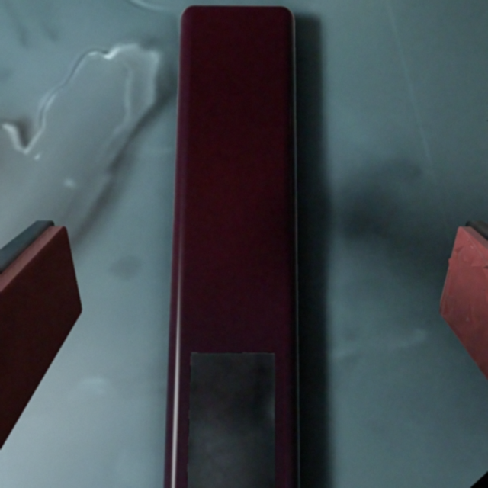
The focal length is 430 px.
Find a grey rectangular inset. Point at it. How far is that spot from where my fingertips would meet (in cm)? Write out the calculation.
Where the fingertips would meet: pixel (259, 269), depth ≈ 9.3 cm
Grey rectangular inset: pixel (221, 386), depth ≈ 14.5 cm
Forward = object depth - fingertip depth = 14.5 - 9.3 = 5.2 cm
Right of the fingertips ≈ -1.1 cm
Down from the fingertips ≈ 4.3 cm
Total distance = √(forward² + right² + down²) = √(5.2² + (-1.1)² + 4.3²) = 6.8 cm
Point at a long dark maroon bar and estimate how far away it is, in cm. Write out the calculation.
Location: (211, 280)
Edge pixels: (171, 246), (297, 246)
Apparent size = 297 - 171 = 126 px
Real size ≈ 4.5 cm
Distance = focal length · real size / apparent size = 430 · 4.5 / 126 = 15.4 cm
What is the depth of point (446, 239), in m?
0.173
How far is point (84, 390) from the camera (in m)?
0.163
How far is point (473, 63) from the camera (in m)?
0.186
